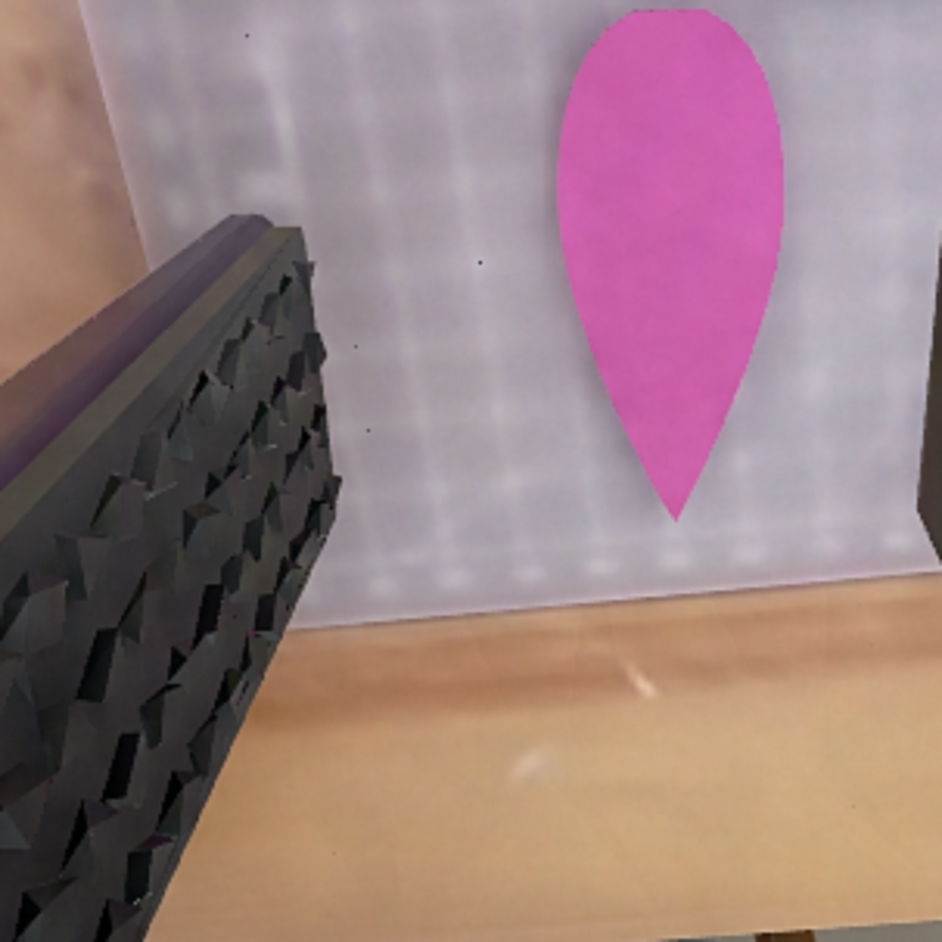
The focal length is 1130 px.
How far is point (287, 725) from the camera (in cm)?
16.6
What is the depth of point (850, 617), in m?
0.16
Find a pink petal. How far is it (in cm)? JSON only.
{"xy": [694, 94], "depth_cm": 12.8}
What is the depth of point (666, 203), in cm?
13.2
